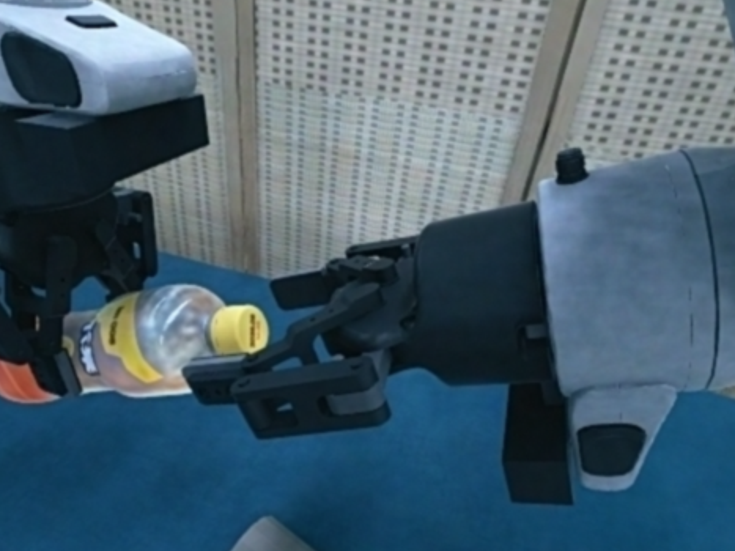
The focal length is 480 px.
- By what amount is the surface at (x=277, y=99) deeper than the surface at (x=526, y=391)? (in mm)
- 623 millimetres
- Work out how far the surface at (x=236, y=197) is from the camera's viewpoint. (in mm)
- 947 millimetres
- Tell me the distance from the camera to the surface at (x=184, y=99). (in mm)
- 247 millimetres
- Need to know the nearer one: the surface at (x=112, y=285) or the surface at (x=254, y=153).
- the surface at (x=112, y=285)
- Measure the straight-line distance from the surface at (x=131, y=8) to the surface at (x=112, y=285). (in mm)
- 746 millimetres
